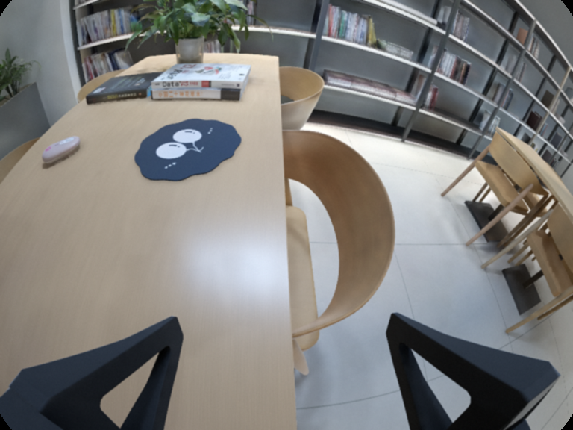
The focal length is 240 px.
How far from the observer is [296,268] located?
0.631 metres

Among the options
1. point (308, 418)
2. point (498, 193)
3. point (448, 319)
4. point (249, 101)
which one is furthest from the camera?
point (498, 193)

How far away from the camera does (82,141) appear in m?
0.403

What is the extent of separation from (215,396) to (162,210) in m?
0.253

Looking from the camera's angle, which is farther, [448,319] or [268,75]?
[448,319]

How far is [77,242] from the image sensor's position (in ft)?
0.829

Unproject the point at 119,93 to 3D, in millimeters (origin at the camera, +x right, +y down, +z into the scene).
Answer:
(-502, -363, 533)

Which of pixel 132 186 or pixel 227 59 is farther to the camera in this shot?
pixel 227 59

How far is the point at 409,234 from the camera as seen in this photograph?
4.574 ft

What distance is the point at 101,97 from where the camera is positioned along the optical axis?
0.527 metres

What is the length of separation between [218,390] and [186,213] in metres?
0.231

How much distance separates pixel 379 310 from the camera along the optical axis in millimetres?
1037

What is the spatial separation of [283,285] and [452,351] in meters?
0.230

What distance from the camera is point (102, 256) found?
0.250 meters

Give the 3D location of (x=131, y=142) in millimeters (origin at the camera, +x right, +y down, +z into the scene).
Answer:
(-324, -152, 415)

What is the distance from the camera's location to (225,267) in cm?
27.6

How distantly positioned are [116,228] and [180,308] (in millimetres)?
158
